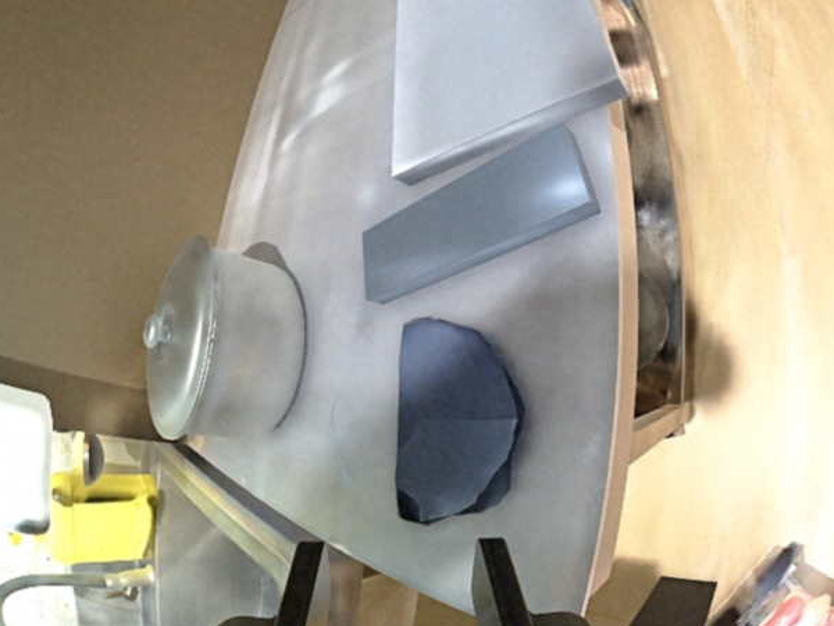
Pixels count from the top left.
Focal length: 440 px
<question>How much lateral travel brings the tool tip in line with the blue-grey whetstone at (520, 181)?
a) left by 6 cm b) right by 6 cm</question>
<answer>b) right by 6 cm</answer>
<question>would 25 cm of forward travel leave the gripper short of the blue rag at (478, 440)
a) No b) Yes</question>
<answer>a) No</answer>
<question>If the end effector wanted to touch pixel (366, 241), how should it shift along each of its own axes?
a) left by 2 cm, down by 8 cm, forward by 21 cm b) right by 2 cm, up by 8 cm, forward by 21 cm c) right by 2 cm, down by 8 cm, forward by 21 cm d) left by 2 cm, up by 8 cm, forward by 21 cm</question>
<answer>d) left by 2 cm, up by 8 cm, forward by 21 cm</answer>
